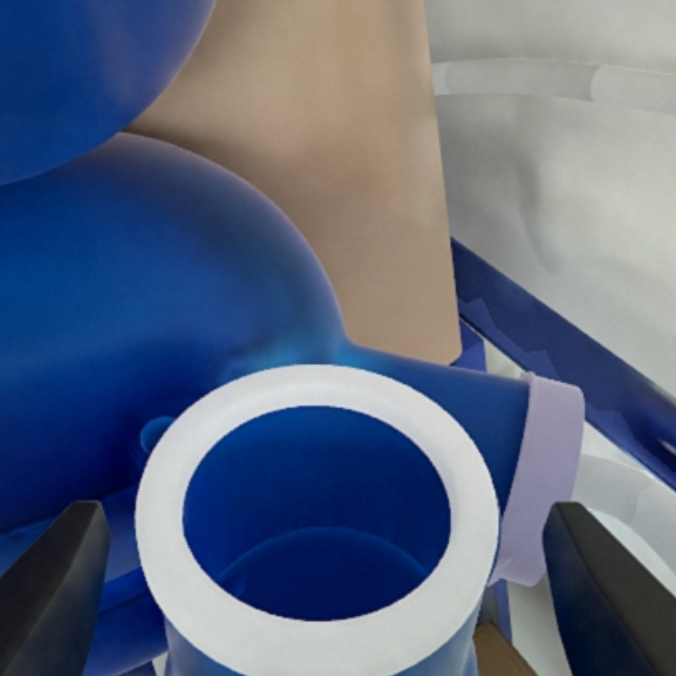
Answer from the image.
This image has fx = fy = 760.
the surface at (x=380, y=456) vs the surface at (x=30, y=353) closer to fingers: The surface at (x=380, y=456)
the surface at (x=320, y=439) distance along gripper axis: 3.0 cm
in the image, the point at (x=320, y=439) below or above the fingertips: Above
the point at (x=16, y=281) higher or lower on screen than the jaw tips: Higher
